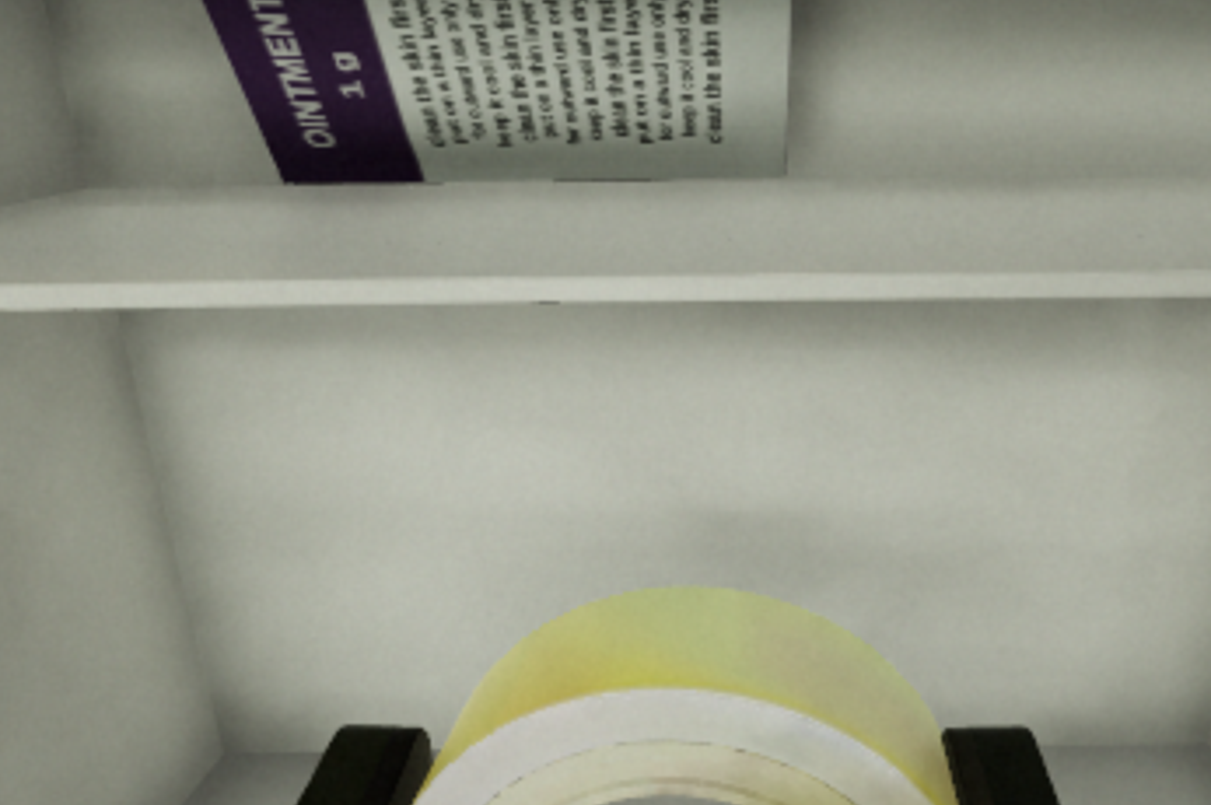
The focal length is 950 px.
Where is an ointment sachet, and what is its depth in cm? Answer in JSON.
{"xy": [701, 12], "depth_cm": 10.1}
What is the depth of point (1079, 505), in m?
0.135
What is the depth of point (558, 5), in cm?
10.0
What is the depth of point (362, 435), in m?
0.130
